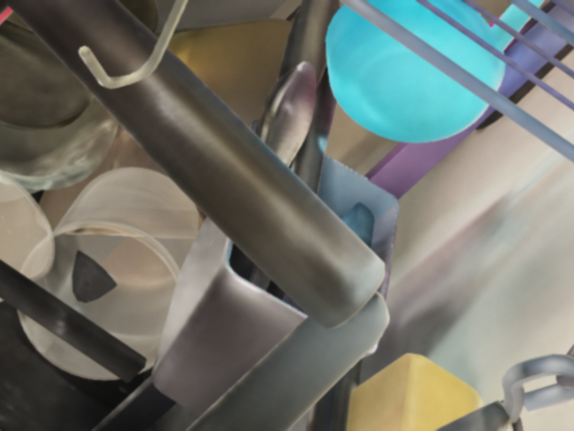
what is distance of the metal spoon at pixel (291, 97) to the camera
roughly 0.982 metres

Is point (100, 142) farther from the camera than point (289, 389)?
yes

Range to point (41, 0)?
roughly 0.763 metres

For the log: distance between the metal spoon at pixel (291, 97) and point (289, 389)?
roughly 0.206 metres

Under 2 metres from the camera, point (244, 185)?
yes

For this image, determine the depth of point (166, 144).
roughly 0.773 metres

